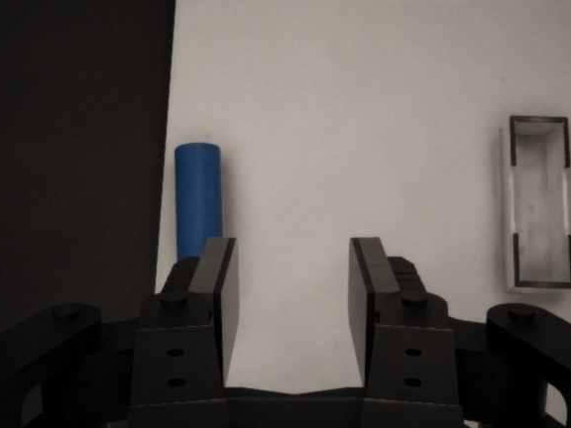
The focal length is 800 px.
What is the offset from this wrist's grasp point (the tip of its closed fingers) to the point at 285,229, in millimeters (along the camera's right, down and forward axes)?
(-2, -12, 71)

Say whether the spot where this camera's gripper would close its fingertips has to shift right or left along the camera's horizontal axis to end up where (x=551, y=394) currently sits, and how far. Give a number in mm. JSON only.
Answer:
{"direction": "right", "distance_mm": 80}

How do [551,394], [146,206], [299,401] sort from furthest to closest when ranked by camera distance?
[146,206], [551,394], [299,401]

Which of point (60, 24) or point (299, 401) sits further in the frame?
point (60, 24)

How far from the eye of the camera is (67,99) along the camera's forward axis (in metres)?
0.27

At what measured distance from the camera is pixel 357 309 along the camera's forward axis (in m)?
0.17

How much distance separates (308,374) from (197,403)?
0.15 meters

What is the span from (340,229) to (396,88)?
52mm

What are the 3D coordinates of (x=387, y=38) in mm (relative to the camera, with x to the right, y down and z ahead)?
(35, -60, 271)

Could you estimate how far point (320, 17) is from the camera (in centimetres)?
27.3

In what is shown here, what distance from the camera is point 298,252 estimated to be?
25.5cm

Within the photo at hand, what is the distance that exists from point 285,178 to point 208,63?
48 millimetres

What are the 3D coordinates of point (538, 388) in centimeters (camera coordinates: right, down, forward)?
(4.4, 3.1, 13.9)

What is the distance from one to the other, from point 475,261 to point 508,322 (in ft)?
0.39

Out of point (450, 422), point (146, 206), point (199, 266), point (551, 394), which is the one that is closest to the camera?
point (450, 422)

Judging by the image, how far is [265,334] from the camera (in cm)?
24.9

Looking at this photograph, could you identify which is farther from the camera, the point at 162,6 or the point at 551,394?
the point at 162,6

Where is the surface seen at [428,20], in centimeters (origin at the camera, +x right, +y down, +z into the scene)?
(4.9, -6.6, 27.3)

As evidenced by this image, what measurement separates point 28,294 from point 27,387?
14.1 centimetres

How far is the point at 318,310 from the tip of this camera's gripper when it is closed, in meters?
0.07

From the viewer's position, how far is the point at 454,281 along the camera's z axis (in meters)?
0.25

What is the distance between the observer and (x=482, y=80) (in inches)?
10.54

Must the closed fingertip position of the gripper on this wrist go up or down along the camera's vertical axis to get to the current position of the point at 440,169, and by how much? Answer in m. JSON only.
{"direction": "up", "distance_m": 0.031}

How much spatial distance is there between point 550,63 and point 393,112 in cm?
5.6

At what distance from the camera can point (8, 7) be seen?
0.925 feet

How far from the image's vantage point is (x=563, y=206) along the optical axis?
0.813 ft

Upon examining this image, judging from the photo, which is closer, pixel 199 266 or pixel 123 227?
pixel 199 266
